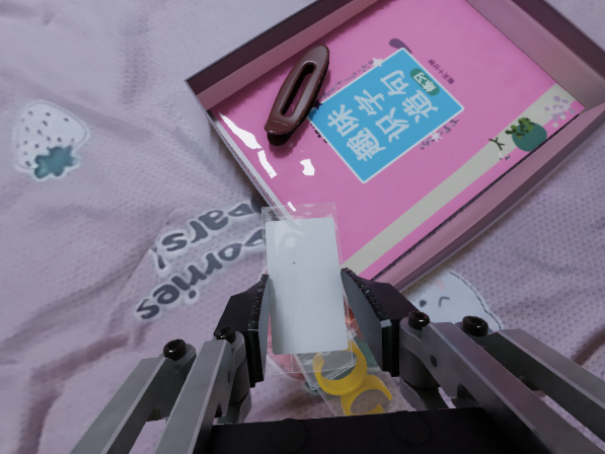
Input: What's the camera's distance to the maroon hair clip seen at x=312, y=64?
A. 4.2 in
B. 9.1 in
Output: B
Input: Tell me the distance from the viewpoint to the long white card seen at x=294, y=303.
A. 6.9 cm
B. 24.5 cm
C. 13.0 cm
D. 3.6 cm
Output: C
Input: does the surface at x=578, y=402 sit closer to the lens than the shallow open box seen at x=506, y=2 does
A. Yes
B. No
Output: A
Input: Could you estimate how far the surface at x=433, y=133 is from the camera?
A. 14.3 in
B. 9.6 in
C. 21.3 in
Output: B
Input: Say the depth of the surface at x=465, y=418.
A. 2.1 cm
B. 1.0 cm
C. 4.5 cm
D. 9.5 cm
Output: C
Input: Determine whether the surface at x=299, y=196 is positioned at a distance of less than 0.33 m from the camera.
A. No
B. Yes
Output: B
